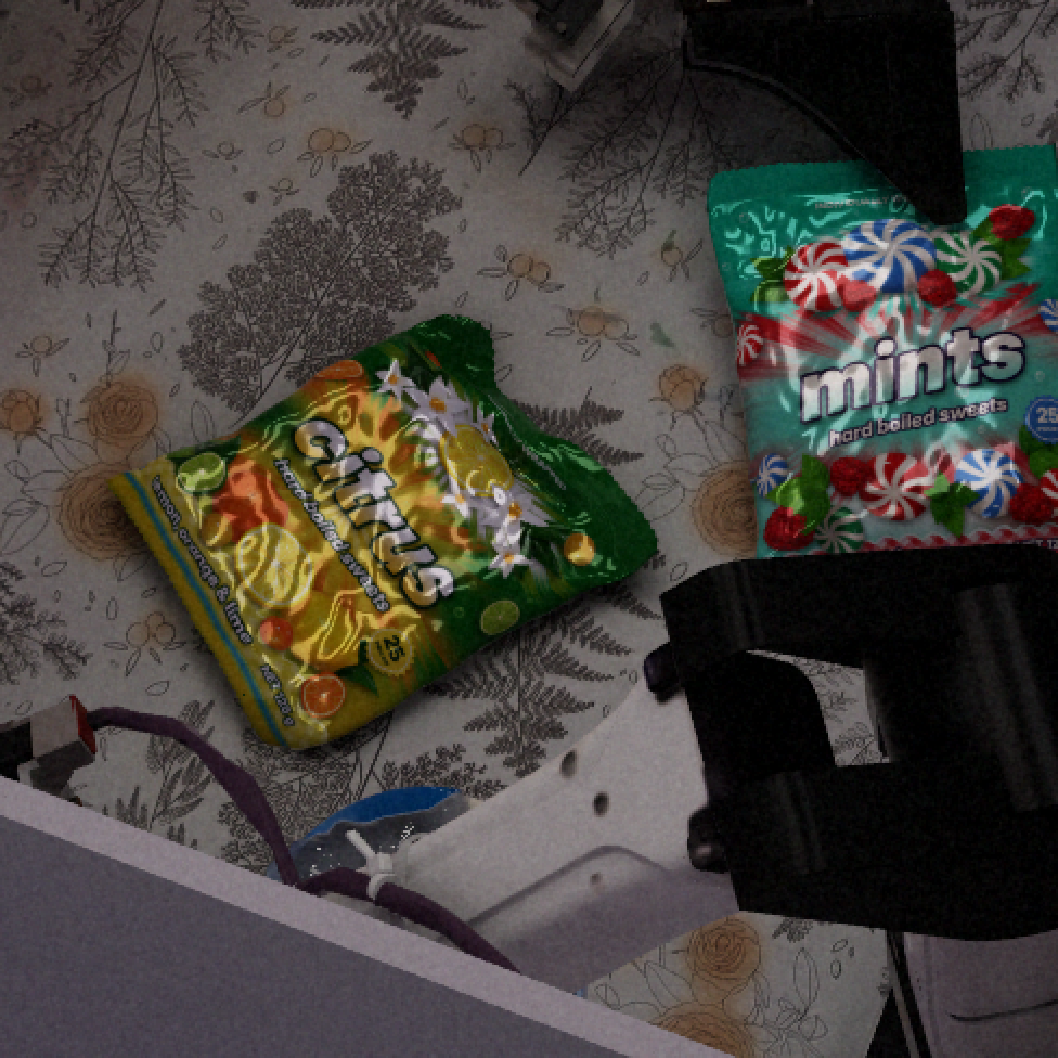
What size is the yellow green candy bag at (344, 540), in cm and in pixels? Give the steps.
Real size: about 15.0 cm
Endpoints: (195, 624), (541, 431)
Size in pixels = sqrt((541 - 195)^2 + (624 - 431)^2) = 396 px
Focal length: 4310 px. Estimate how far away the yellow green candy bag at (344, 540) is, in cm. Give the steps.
Depth = focal length * real size / size in pixels = 4310 * 15.0 / 396 = 163.3 cm
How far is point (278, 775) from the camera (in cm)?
157.4
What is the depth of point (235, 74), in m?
1.722
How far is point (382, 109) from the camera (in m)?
1.716
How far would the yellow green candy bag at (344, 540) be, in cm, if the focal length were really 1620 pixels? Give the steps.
Depth = focal length * real size / size in pixels = 1620 * 15.0 / 396 = 61.4 cm
